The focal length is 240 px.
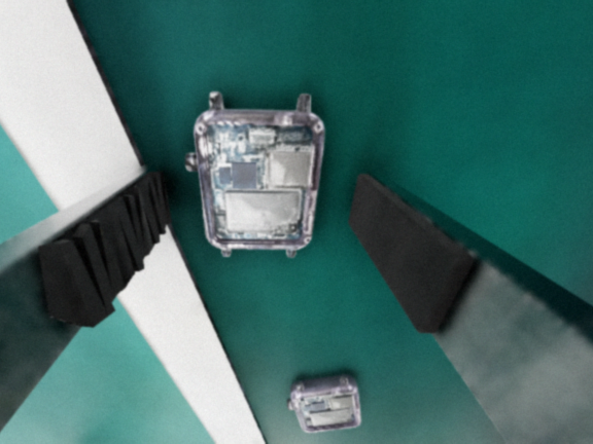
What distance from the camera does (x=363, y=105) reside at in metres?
0.081

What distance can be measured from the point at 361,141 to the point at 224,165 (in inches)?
1.84

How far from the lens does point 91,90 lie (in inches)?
2.50

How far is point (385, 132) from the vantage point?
86 millimetres

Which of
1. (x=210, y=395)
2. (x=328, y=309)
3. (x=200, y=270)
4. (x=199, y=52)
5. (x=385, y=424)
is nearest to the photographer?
(x=199, y=52)

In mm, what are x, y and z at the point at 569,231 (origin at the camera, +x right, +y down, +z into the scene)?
(109, 4, 117)

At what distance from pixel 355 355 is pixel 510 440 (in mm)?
115

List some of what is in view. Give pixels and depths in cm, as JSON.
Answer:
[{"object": "electronic module", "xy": [324, 412], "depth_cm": 15.5}, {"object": "watch module", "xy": [265, 167], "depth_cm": 7.8}]

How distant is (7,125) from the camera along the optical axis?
0.064m

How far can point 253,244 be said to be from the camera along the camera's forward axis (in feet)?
0.291

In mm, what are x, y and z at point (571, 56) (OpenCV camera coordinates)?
(78, -49, 83)

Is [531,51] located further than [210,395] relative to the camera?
No

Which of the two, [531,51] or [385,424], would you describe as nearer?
[531,51]

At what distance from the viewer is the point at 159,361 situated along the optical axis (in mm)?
126

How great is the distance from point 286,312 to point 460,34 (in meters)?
0.120

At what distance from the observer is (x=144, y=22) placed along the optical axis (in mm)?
61

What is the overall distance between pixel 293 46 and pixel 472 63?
0.053 metres

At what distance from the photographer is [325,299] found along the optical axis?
120mm
